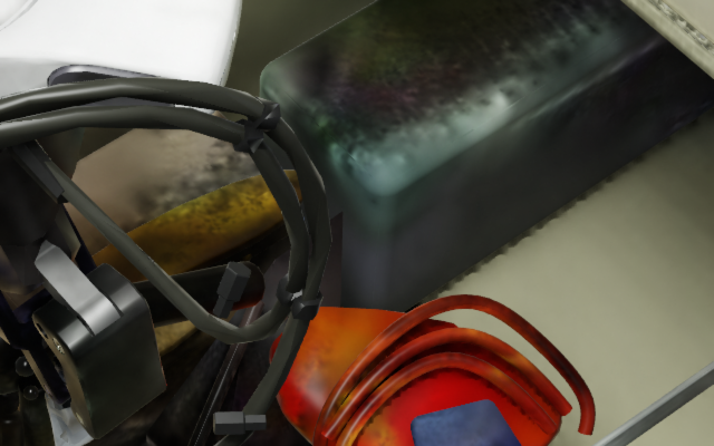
The depth at the spot at pixel column 172, row 213 is 929 mm.
Comparing the spot at pixel column 239, row 112 with the spot at pixel column 341, row 357, the object at greater depth is the spot at pixel column 341, row 357.
Seen from the camera, the spot at pixel column 613, row 149 lies at a depth of 1082 mm.
The depth at the spot at pixel column 649, row 296 is 1068 mm.
From the viewpoint of this photo, the spot at pixel column 325, row 419 is 873 mm away.
Relative to the camera, the spot at pixel column 443, row 132 sits at a depth of 978 mm.
